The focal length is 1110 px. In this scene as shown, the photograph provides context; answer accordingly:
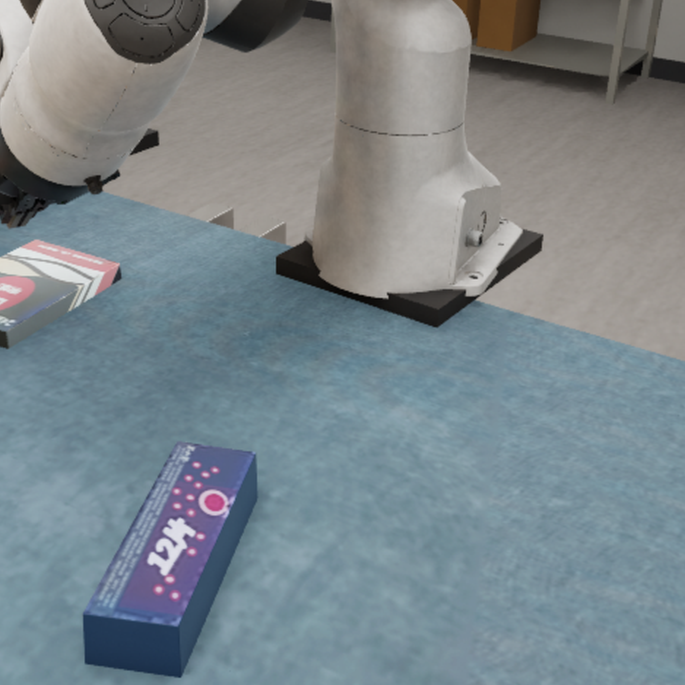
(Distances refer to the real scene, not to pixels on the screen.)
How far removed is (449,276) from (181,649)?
0.469m

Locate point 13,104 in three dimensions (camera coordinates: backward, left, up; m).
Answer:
(-0.692, 0.203, 0.147)

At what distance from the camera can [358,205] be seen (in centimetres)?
93.3

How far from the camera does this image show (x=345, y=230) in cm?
94.9

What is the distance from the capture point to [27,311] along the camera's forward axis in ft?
2.961

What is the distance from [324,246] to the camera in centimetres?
97.7

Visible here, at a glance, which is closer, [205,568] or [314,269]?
[205,568]

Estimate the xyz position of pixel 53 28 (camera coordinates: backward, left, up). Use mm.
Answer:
(-612, 158, 172)

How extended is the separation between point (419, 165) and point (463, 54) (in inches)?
3.72

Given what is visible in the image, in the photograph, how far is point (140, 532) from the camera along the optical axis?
629 mm

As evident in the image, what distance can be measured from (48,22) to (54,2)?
12 mm

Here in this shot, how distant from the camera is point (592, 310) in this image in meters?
2.627

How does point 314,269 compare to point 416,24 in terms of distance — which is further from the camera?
point 314,269

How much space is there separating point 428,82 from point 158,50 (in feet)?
1.069

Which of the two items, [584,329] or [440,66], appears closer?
[440,66]

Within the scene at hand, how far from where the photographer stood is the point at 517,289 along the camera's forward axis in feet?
8.896

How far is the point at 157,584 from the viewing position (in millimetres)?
591

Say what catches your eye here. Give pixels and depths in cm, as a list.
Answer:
- dark blue box (200, 525): 63.7 cm
